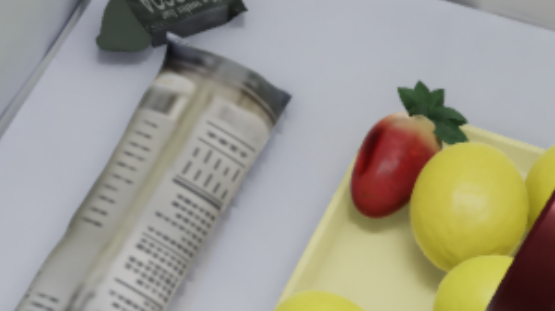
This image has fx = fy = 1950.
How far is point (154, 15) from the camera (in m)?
1.105
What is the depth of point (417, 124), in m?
1.014
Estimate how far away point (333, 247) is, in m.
1.014
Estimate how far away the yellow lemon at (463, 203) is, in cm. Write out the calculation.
True size ≈ 6.0 cm
Edge pixels: (410, 217), (527, 188)
Size in pixels = √((527 - 410)² + (217 - 188)²) = 121 px
Distance = focal length · true size / size in pixels = 1950 · 6.0 / 121 = 96.7 cm
